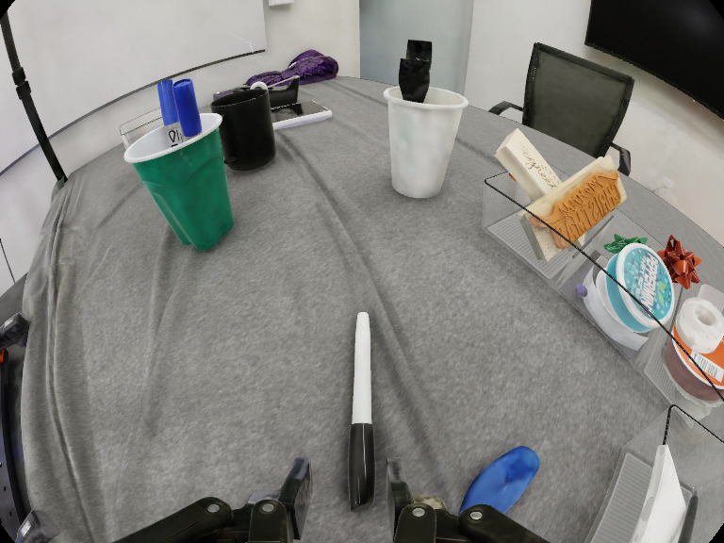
**Question:** how far the wooden stamp block at pixel [572, 211] from gripper fingers
A rough figure will do. Say it as you would aloud.
**Answer:** Twenty-eight centimetres.

**Question:** hmm, the red gift bow at pixel [672, 257]... left of my hand or right?
**Answer:** Right.

**Question:** What is the white cup at pixel [422, 175]'s position relative to the fingertips, in the tool frame? A rough figure will do. Say it as you would aloud.
**Answer:** Seven centimetres to the right; twenty-one centimetres up; eighteen centimetres forward.

**Question:** Which ways, and how much each, should the gripper shift so its fingertips land on the green cup at pixel [198, 202]? A rough figure will do. Say it as you would aloud.
**Answer:** Fourteen centimetres to the left; seventeen centimetres up; eleven centimetres forward.

